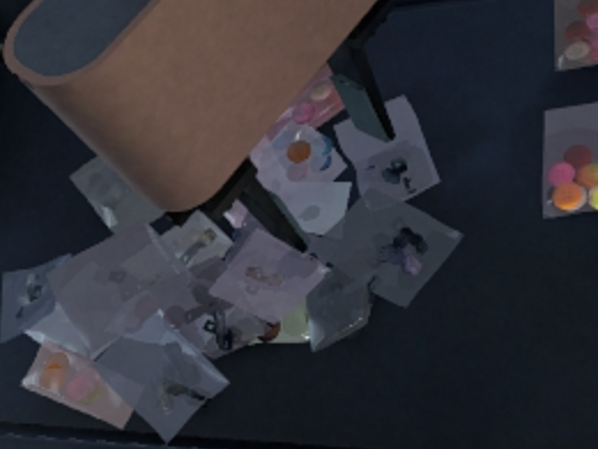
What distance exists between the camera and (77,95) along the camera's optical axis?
0.934ft

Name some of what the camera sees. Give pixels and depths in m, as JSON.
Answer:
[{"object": "hardware packet", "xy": [274, 284], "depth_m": 0.487}]

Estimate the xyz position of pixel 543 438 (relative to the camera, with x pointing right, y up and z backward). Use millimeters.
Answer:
(112, -98, -400)

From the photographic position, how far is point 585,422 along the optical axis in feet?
1.30

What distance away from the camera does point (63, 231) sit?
600 millimetres

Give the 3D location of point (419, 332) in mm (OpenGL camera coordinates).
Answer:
(62, -55, -453)

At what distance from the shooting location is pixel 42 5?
0.30 meters

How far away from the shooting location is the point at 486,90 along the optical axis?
512 millimetres

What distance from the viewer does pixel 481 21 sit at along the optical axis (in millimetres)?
540

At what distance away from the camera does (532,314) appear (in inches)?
16.99

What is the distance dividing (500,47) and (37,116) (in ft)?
1.14

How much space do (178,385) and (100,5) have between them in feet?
0.82

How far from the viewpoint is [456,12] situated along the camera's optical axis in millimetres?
553
